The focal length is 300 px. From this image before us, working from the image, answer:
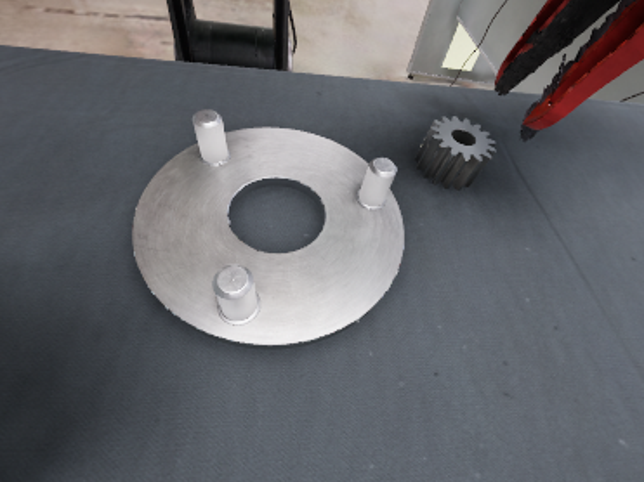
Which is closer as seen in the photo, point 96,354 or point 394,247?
point 96,354

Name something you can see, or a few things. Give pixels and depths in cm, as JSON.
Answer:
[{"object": "silver carrier", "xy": [358, 195], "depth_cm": 17.3}, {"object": "silver gear", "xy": [455, 144], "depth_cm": 18.2}]

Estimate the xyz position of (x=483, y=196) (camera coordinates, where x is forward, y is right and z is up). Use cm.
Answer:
(19.8, 10.7, 2.9)

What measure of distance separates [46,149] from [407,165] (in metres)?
0.215

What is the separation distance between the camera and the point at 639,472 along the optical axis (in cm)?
12.1

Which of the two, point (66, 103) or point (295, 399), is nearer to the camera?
point (295, 399)

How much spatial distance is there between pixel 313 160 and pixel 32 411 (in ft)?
0.544

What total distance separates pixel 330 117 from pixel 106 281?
17.4 centimetres

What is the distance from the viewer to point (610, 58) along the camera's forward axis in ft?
0.377

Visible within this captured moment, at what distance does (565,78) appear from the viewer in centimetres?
12.8

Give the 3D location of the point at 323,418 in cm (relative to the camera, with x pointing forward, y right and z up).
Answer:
(11.7, 0.1, -7.0)

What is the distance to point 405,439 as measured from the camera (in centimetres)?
11.7

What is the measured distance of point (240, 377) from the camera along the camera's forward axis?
122 millimetres

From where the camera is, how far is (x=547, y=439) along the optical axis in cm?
12.3

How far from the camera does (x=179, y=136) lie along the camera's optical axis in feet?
0.630

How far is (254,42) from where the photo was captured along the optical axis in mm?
492

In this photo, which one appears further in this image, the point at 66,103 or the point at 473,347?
the point at 66,103

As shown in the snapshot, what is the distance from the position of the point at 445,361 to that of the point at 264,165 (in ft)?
0.456
